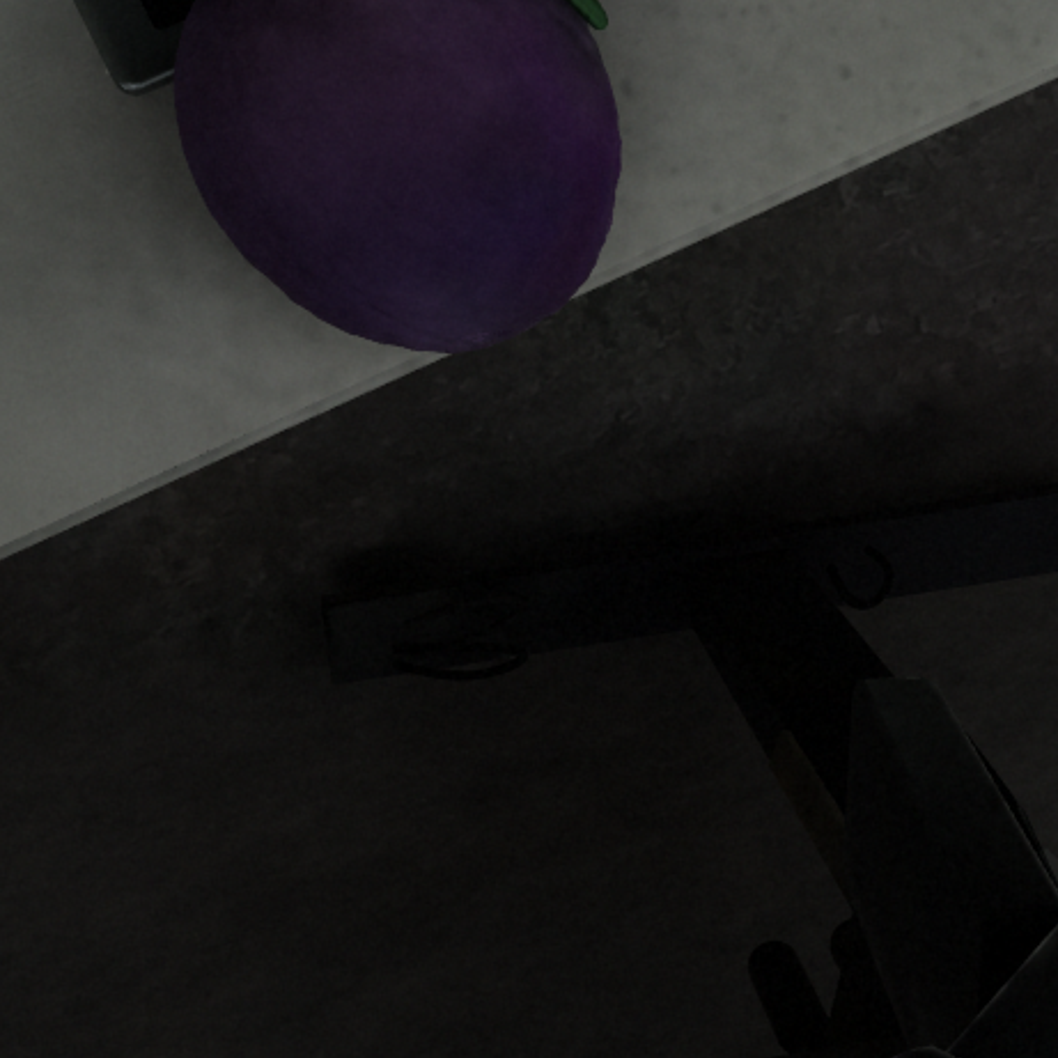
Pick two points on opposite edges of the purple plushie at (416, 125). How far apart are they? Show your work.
Real span ~ 7.4 cm
Edges: (174, 66), (619, 175)
Span in pixels = sqrt((619 - 174)**2 + (175 - 66)**2) = 458 px
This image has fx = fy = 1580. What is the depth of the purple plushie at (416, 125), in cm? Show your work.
Depth = focal length * real span / span in pixels = 1580 * 7.4 / 458 = 25.5 cm
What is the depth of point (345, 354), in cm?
30.9
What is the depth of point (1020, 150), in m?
1.220
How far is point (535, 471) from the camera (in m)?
1.243
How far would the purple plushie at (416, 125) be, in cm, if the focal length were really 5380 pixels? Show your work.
Depth = focal length * real span / span in pixels = 5380 * 7.4 / 458 = 86.9 cm
